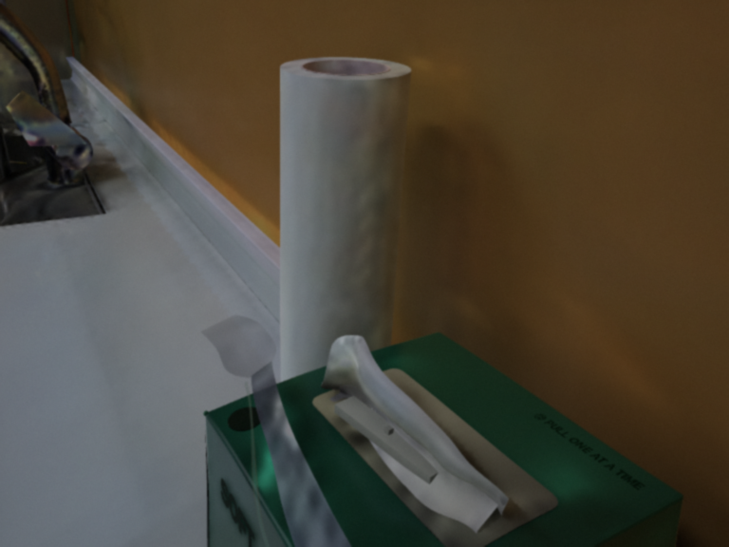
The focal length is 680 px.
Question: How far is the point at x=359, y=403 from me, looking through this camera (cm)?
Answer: 22.3 centimetres

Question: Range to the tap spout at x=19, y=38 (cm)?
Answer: 79.5 centimetres

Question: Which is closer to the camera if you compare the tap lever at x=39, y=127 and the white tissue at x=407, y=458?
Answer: The white tissue

